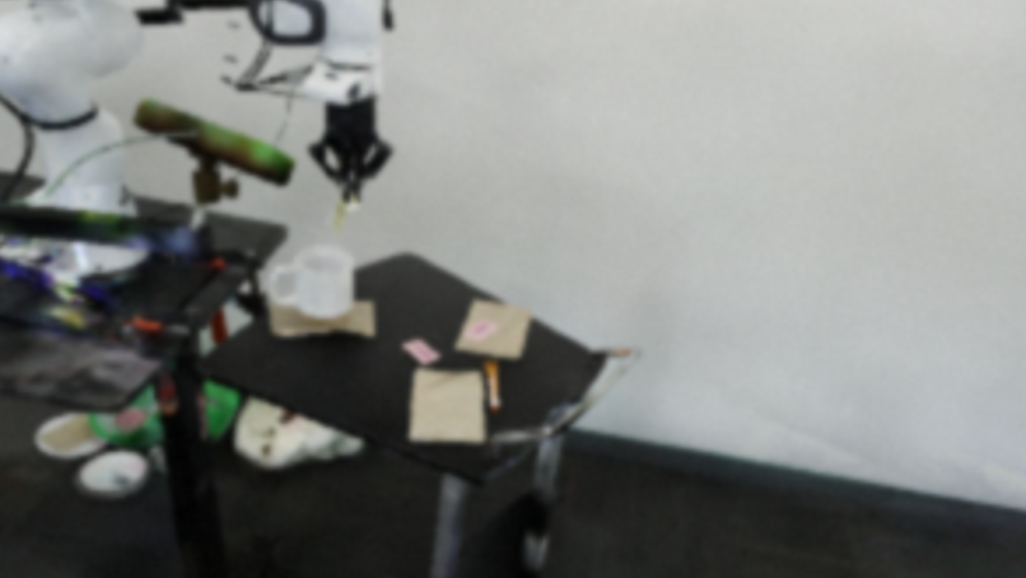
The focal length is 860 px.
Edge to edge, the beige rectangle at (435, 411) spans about 0.4 feet.
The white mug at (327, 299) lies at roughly 4.5 feet from the camera.
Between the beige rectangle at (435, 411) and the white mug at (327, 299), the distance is 0.9 feet.
